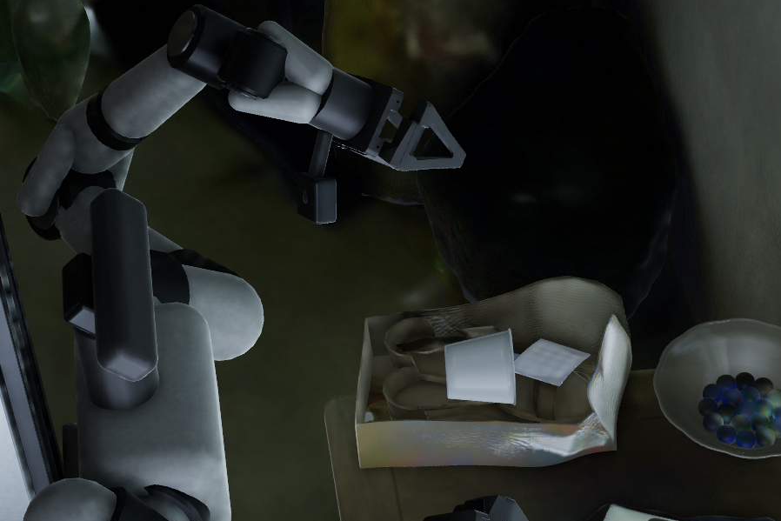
Work out how far the translucent white plastic cup is from the camera's viewpoint. Answer in meters.
=> 2.0 metres
0.03 metres of clearance, enough for the translucent white plastic cup?
=> no
